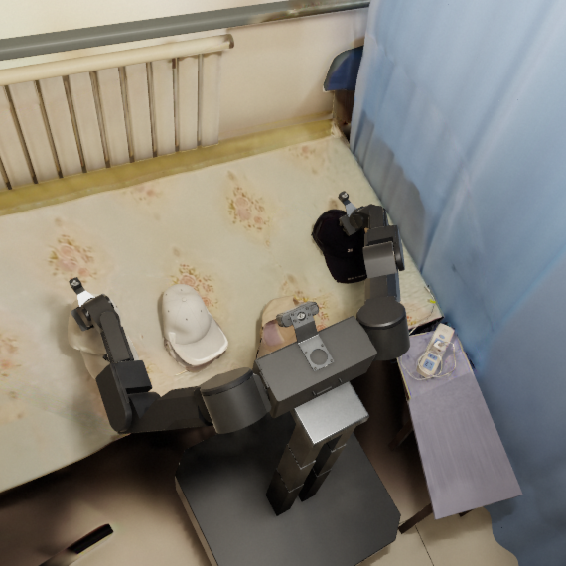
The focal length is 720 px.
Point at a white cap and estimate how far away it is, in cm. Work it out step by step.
Location: (179, 319)
Opposite edges: (165, 290), (210, 360)
Size in pixels = √((210 − 165)² + (360 − 290)²) = 83 px
True size ≈ 25.9 cm
Depth = focal length × true size ÷ size in pixels = 720 × 25.9 ÷ 83 = 224.7 cm
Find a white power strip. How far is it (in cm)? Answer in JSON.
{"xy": [446, 333], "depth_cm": 251.9}
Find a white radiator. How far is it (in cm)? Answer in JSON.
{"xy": [211, 55], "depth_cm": 232.5}
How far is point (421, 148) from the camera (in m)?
2.306
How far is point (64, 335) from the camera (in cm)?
223.0
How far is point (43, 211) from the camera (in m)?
2.417
